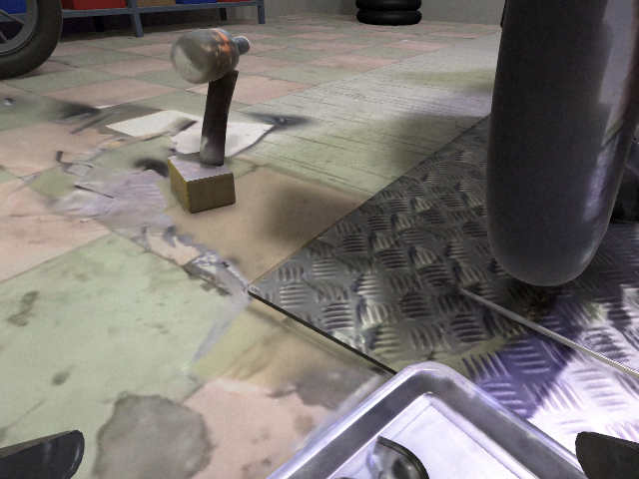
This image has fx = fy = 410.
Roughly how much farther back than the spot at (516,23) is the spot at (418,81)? 1195 millimeters.
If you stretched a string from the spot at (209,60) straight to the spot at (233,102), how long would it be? 670 millimeters.
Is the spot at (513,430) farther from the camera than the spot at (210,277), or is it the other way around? The spot at (210,277).
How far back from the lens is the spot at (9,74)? 1366 millimeters.
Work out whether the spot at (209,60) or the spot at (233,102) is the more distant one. The spot at (233,102).
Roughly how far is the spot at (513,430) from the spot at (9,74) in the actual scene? 1718 millimeters.
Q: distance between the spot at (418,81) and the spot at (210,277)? 1200 millimeters.
